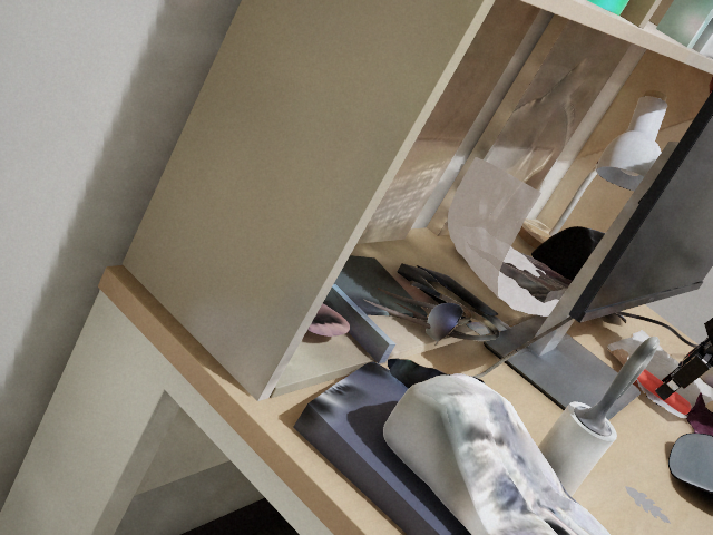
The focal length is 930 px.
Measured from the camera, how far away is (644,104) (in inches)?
64.14

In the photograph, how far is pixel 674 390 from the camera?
1.487m

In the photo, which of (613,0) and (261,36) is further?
(613,0)

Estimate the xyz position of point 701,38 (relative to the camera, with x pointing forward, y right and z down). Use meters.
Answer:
(1.336, 0.495, -0.329)

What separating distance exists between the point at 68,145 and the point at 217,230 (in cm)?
17.3

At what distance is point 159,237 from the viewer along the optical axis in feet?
3.374

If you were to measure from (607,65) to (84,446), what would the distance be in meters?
1.137

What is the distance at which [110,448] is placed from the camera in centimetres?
107.0

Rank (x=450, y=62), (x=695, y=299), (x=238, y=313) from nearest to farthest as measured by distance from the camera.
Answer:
(x=450, y=62)
(x=238, y=313)
(x=695, y=299)

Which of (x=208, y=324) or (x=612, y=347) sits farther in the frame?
(x=612, y=347)

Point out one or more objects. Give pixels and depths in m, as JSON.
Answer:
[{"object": "white desk lamp", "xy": [623, 157], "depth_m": 1.585}, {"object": "lint roller", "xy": [578, 427], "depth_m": 1.035}, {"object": "thin irregular sheet", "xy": [472, 231], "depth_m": 1.482}]

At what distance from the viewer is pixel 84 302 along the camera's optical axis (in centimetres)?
107.3

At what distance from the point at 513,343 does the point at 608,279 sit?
31.1 centimetres

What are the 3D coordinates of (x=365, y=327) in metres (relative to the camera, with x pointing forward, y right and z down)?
(1.136, 0.012, 0.073)

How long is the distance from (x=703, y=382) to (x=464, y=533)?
941mm

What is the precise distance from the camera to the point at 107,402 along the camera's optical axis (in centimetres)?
106.7

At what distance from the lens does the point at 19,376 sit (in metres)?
1.071

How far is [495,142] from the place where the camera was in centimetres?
154.4
